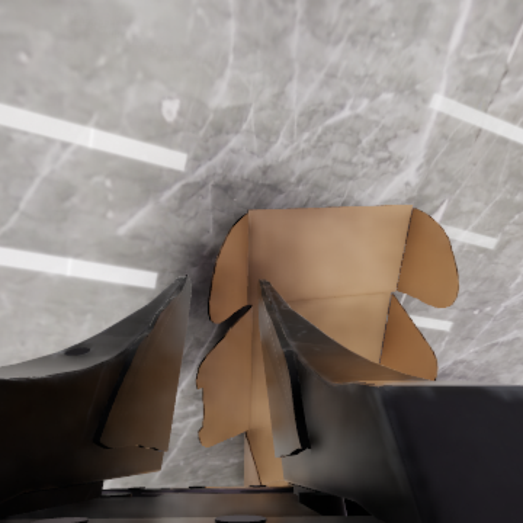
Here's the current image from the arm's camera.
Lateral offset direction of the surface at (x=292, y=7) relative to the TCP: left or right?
Right.
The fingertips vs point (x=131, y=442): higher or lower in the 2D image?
Higher.
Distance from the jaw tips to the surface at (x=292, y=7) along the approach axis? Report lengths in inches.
4.1 in.
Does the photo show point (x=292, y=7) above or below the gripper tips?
Above.
